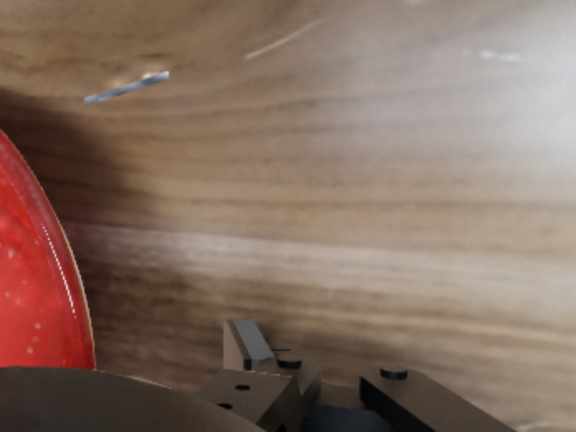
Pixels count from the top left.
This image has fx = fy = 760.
Prompt: From this vantage point, how far off is the spot at (120, 181)?
Response: 217 millimeters.

Prompt: Estimate depth: the spot at (93, 70).
Response: 217 millimeters.

Prompt: The spot at (475, 164) is it farther from camera than the spot at (139, 235)?
Response: No.

Prompt: Camera-to-spot at (181, 96) range?
Response: 209 millimeters.

Prompt: Straight-line distance, the spot at (376, 361) to the spot at (345, 93)?
Response: 68 millimeters.

Prompt: What distance is the spot at (376, 361) from the camera at?
Response: 198 millimeters.

Prompt: How far is the spot at (345, 93) from me, looking through this camera?
Response: 196 millimeters.

Prompt: Any idea how far the spot at (139, 235) is from the spot at (475, 164)?
Response: 92 millimeters.

